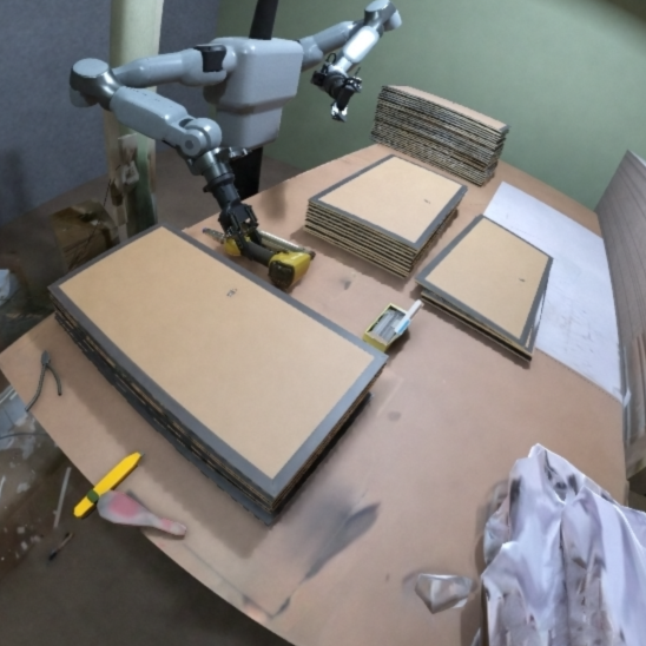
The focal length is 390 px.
camera proximity pixel <498, 315> vs pixel <170, 111>:
pixel <170, 111>
how much farther pixel <310, 66> is than the yellow black nail gun located at <290, 262> (inches):
14.6
shallower of pixel <282, 197> and pixel <243, 323>:
pixel <243, 323>
straight-line distance pixel <498, 315> to the yellow black nail gun located at <290, 262> (inches):
19.5
